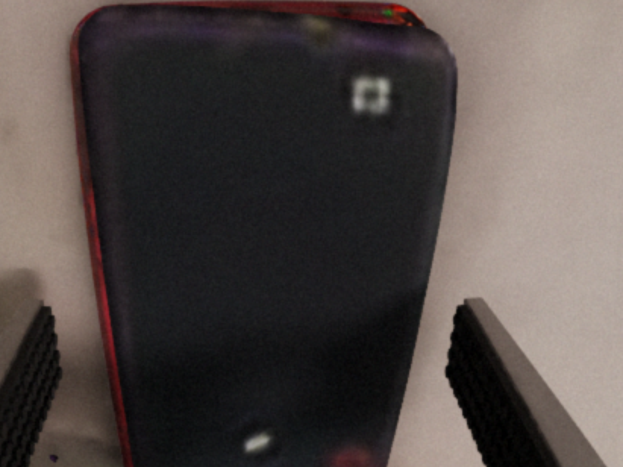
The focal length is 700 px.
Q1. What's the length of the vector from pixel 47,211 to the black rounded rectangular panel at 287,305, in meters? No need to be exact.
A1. 0.07 m.

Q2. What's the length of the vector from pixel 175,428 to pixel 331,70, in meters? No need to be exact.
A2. 0.12 m.

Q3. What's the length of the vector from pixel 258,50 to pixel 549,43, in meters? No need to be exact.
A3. 0.07 m.

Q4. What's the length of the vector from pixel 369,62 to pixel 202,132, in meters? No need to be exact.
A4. 0.04 m.

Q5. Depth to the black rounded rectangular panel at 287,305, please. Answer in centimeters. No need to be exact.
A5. 18 cm.

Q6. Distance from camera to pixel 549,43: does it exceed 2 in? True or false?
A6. True.

